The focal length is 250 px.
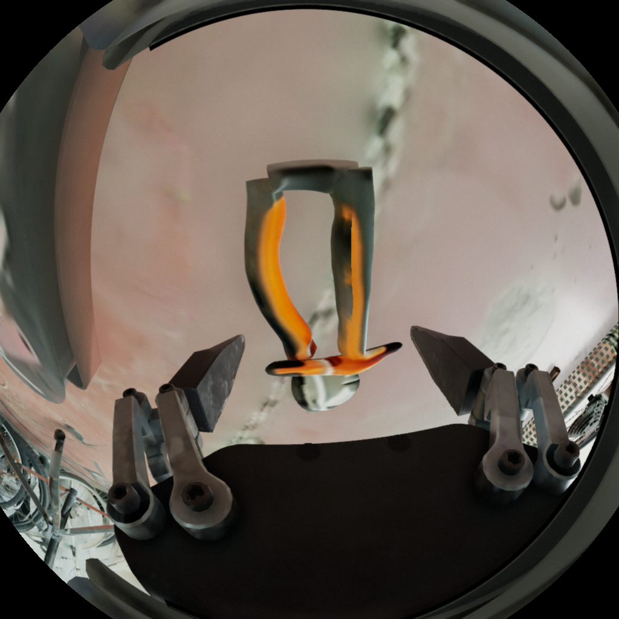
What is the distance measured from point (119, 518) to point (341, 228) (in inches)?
4.95

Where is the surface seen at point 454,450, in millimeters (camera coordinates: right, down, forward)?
(30, 29, 41)

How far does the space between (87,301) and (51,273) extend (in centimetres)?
4.2

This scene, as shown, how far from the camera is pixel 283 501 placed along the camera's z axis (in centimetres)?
3.5

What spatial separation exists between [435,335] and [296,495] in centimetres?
9.1

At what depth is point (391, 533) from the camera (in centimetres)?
2.7

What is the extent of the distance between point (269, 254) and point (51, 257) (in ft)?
0.519

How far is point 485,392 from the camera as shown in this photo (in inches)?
2.50

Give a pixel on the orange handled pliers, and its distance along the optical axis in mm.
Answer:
(265, 272), 128 mm

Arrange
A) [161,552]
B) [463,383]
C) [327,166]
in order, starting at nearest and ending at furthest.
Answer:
1. [161,552]
2. [463,383]
3. [327,166]

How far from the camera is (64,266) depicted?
4.15 inches

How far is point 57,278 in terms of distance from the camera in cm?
11.8

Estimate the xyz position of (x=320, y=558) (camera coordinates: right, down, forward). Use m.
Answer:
(0.002, 0.037, 0.024)

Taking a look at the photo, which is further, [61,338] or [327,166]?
[61,338]

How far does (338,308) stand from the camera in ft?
0.475

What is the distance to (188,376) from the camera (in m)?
0.079

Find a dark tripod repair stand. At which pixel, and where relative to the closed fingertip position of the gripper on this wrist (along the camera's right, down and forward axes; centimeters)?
[60, 437], offset (-53.8, 25.9, 15.6)

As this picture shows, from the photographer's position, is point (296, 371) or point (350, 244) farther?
point (296, 371)

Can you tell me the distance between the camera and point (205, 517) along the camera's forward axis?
1.02 inches
